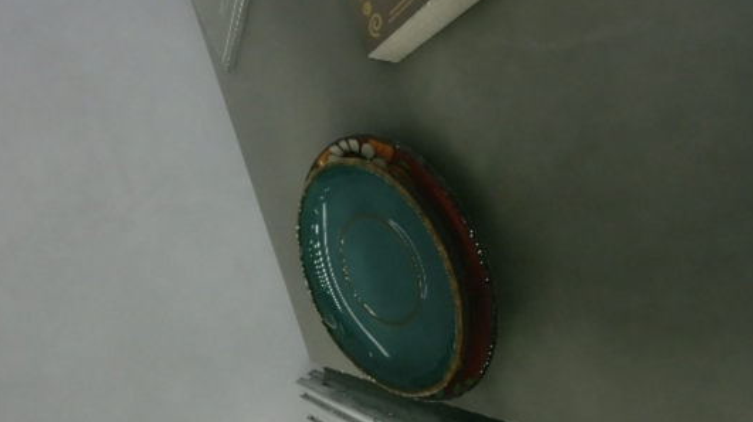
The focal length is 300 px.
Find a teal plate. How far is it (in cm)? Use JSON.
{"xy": [348, 224], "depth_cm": 19.9}
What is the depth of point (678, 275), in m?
0.097
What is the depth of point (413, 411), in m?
0.252
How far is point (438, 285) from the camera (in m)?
0.152
